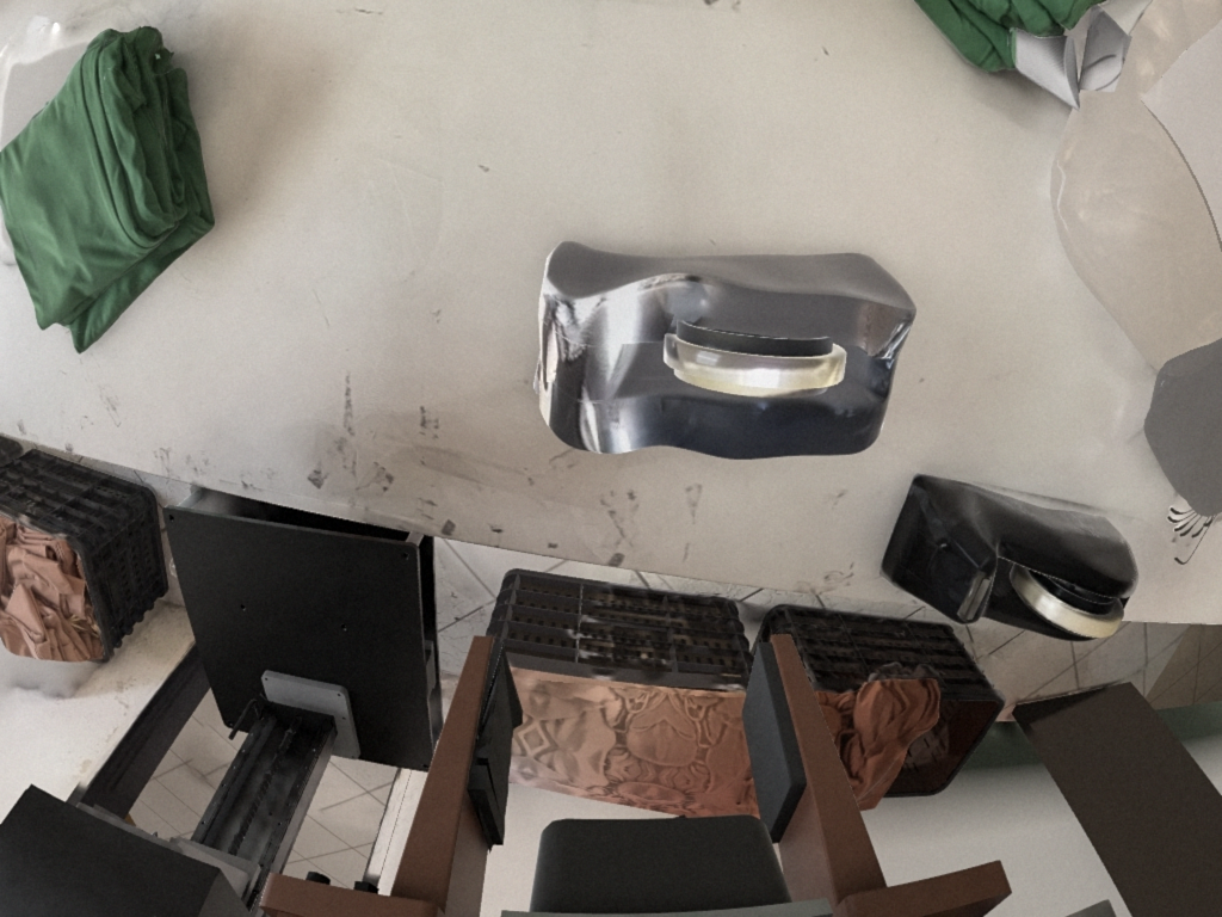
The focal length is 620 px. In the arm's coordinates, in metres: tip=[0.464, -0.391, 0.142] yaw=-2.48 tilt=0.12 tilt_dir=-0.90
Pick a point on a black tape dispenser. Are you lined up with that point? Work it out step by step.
Black tape dispenser: pixel (951, 524)
Going straight down, the gripper lands at: (620, 411)
Error right in the picture ~ 0.204 m
Error up in the picture ~ -0.072 m
Picture right, in the arm's axes = (cos(yaw), sin(yaw)) = (cos(-2.48), sin(-2.48)) = (-0.789, -0.614)
Picture up, in the arm's axes = (-sin(yaw), cos(yaw)) = (0.614, -0.789)
Move = error right * picture right + error up * picture up = 0.204 * (-0.789, -0.614) + (-0.072) * (0.614, -0.789) = (-0.205, -0.068) m
Target = tip + move = (0.464, -0.391) + (-0.205, -0.068) = (0.259, -0.459) m
Length of the move = sqrt((-0.205)**2 + (-0.068)**2) = 0.216 m
Lined up (within 0.02 m)? 0.216 >= 0.02, so no
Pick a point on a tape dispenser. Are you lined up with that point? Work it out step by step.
Tape dispenser: pixel (616, 377)
Going straight down, the gripper lands at: (620, 411)
Error right in the picture ~ -0.002 m
Error up in the picture ~ 0.015 m
Picture right, in the arm's axes = (cos(yaw), sin(yaw)) = (cos(-2.48), sin(-2.48)) = (-0.789, -0.614)
Picture up, in the arm's axes = (-sin(yaw), cos(yaw)) = (0.614, -0.789)
Move = error right * picture right + error up * picture up = -0.002 * (-0.789, -0.614) + 0.015 * (0.614, -0.789) = (0.011, -0.011) m
Target = tip + move = (0.464, -0.391) + (0.011, -0.011) = (0.475, -0.402) m
Length of the move = sqrt(0.011**2 + (-0.011)**2) = 0.016 m
Lined up (within 0.02 m)? 0.016 < 0.02, so yes
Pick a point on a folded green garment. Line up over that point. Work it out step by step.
Folded green garment: pixel (80, 183)
Going straight down, the gripper lands at: (620, 411)
Error right in the picture ~ -0.328 m
Error up in the picture ~ 0.152 m
Picture right, in the arm's axes = (cos(yaw), sin(yaw)) = (cos(-2.48), sin(-2.48)) = (-0.789, -0.614)
Picture up, in the arm's axes = (-sin(yaw), cos(yaw)) = (0.614, -0.789)
Move = error right * picture right + error up * picture up = -0.328 * (-0.789, -0.614) + 0.152 * (0.614, -0.789) = (0.352, 0.081) m
Target = tip + move = (0.464, -0.391) + (0.352, 0.081) = (0.816, -0.310) m
Length of the move = sqrt(0.352**2 + 0.081**2) = 0.361 m
Lined up to begin with (within 0.02 m)? 0.361 >= 0.02, so no
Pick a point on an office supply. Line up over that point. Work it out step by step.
Office supply: pixel (729, 373)
Going straight down, the gripper lands at: (620, 411)
Error right in the picture ~ 0.044 m
Error up in the picture ~ 0.032 m
Picture right, in the arm's axes = (cos(yaw), sin(yaw)) = (cos(-2.48), sin(-2.48)) = (-0.789, -0.614)
Picture up, in the arm's axes = (-sin(yaw), cos(yaw)) = (0.614, -0.789)
Move = error right * picture right + error up * picture up = 0.044 * (-0.789, -0.614) + 0.032 * (0.614, -0.789) = (-0.015, -0.052) m
Target = tip + move = (0.464, -0.391) + (-0.015, -0.052) = (0.449, -0.443) m
Length of the move = sqrt((-0.015)**2 + (-0.052)**2) = 0.054 m
Lined up to begin with (within 0.02 m)? 0.054 >= 0.02, so no
